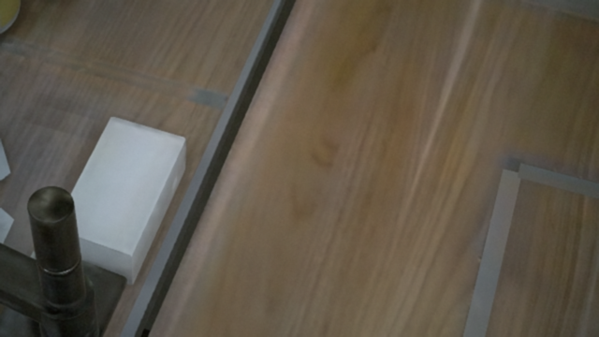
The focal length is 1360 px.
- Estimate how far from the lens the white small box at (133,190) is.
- 1.22 m.
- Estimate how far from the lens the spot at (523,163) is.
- 1.28 m.
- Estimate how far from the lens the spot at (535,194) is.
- 1.26 m.
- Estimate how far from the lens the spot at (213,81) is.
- 1.37 m.
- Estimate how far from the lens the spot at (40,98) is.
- 1.34 m.
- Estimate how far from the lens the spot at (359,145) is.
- 1.28 m.
